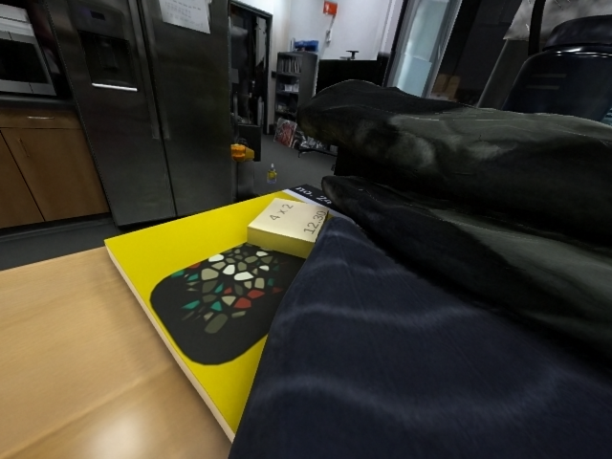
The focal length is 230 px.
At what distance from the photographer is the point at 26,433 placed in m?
0.066

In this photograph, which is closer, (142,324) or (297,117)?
(142,324)

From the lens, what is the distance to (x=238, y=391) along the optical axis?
70 mm

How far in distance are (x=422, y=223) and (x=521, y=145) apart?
0.051 m

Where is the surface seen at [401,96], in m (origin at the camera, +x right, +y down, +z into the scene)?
(0.062, -0.087, 0.150)

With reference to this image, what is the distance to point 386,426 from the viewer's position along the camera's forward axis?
0.045 m

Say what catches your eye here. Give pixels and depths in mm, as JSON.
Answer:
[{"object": "black gloves", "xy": [513, 150], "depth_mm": 97}]

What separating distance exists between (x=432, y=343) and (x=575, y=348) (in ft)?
0.163

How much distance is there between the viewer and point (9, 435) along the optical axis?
6.5 cm

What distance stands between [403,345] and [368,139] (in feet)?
0.355

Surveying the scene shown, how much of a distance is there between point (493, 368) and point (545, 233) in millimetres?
75

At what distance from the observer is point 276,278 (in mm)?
113

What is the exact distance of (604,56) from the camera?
0.208 metres

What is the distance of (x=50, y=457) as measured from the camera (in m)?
0.062

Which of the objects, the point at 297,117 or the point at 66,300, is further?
the point at 297,117

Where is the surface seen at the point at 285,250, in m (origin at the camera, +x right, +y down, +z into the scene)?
(-0.012, 0.012, 0.130)

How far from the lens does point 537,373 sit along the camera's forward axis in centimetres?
6.1

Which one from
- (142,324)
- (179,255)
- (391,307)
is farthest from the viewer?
(179,255)
